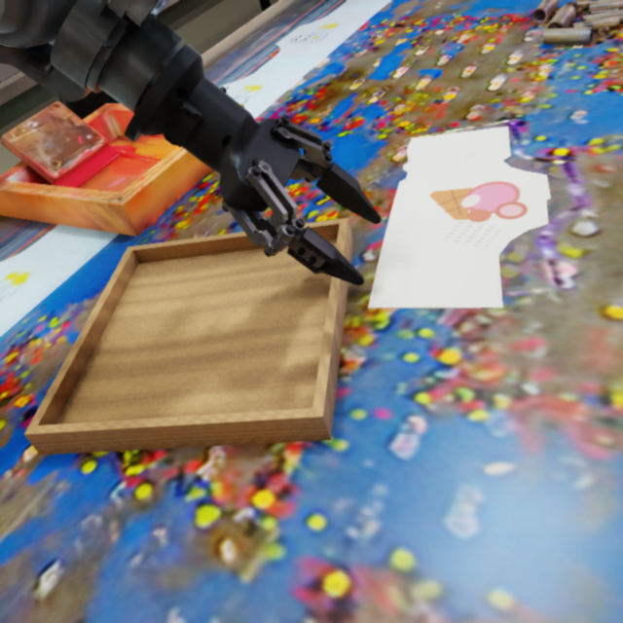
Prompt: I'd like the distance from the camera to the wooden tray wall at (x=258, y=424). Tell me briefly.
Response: Estimated at 445 millimeters.

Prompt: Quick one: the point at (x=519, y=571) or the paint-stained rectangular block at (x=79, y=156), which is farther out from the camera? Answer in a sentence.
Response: It would be the paint-stained rectangular block at (x=79, y=156).

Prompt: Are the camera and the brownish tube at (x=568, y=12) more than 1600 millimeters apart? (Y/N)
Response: N

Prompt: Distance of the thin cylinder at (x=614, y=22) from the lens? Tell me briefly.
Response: Maybe 848 millimeters.

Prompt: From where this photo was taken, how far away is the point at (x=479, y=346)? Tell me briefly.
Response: Close to 482 millimeters.

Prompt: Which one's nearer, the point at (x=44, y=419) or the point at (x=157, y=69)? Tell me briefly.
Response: the point at (x=157, y=69)

